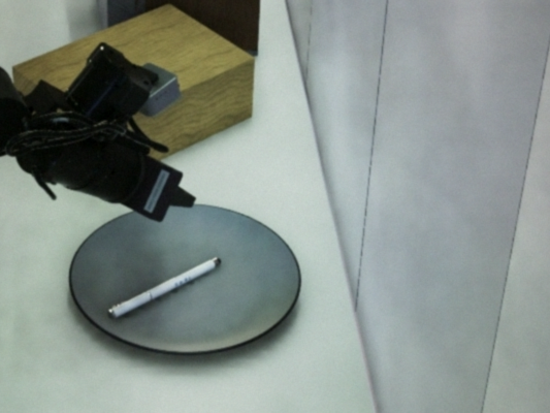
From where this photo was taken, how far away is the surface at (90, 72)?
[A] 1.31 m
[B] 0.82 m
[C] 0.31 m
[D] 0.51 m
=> A
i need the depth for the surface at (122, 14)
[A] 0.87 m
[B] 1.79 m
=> B
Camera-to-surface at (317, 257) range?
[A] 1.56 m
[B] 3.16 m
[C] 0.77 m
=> A
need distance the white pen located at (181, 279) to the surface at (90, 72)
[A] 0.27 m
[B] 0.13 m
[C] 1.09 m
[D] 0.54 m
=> A
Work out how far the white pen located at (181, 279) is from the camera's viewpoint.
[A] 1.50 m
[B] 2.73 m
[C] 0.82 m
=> A
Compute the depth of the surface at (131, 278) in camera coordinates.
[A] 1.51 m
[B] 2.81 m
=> A
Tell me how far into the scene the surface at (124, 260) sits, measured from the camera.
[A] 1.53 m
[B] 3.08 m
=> A
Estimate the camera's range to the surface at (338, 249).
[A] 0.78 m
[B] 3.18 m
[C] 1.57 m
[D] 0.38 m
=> C
